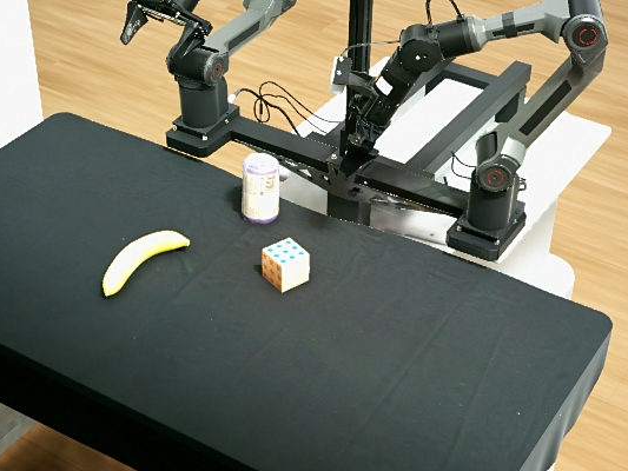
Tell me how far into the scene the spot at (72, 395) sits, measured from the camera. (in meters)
1.88 m, roughly.
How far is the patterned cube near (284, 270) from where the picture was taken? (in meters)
It's about 2.01 m away.
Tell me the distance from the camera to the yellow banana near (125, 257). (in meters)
2.04 m.
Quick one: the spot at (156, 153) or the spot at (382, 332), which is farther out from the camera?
My answer is the spot at (156, 153).
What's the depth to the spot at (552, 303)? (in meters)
That's 2.02 m.
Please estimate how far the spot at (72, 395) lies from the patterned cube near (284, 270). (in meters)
Around 0.39 m.
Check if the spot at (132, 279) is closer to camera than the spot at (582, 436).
Yes.
